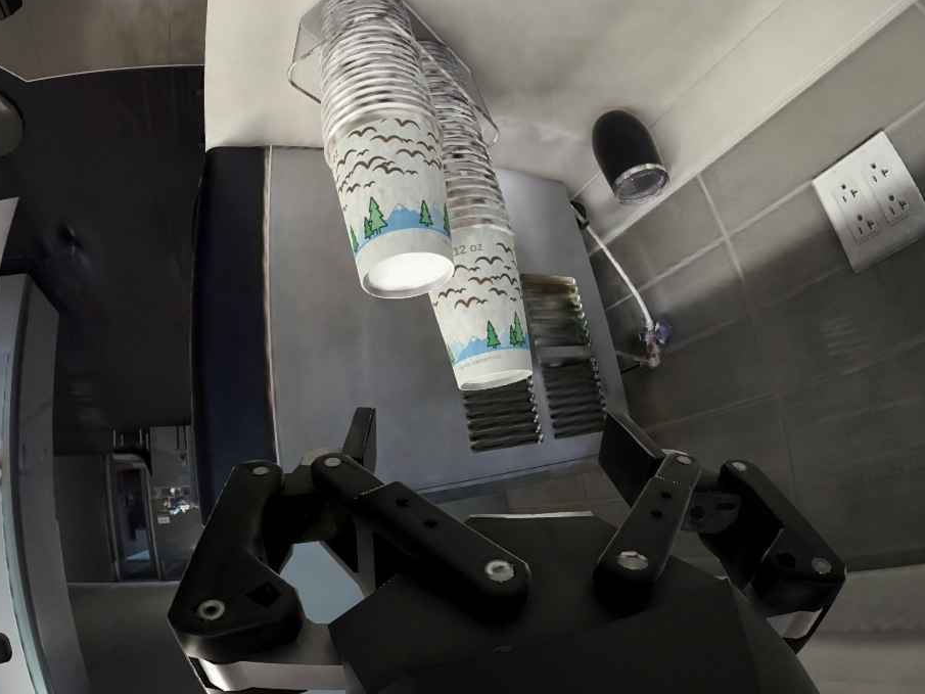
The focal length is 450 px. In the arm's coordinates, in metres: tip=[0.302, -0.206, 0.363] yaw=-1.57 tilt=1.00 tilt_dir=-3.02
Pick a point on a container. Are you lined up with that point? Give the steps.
Container: pixel (339, 13)
Where the gripper would land if it went straight down: above the picture
Gap right in the picture ≈ -0.042 m
Gap up in the picture ≈ -0.030 m
Picture right, in the arm's axes = (cos(yaw), sin(yaw)) = (cos(-1.57), sin(-1.57)) = (0.001, -1.000)
Picture up, in the arm's axes = (-sin(yaw), cos(yaw)) = (1.000, 0.001)
Move = gap right × picture right + gap up × picture up = -0.042 × (0.001, -1.000) + (-0.030) × (1.000, 0.001) = (-0.030, 0.042) m
Goal = tip + move = (0.302, -0.206) + (-0.030, 0.042) = (0.272, -0.164) m
Length of the move = √((-0.030)² + 0.042²) = 0.052 m
Lined up (within 0.02 m)? 0.052 ≥ 0.02, so no
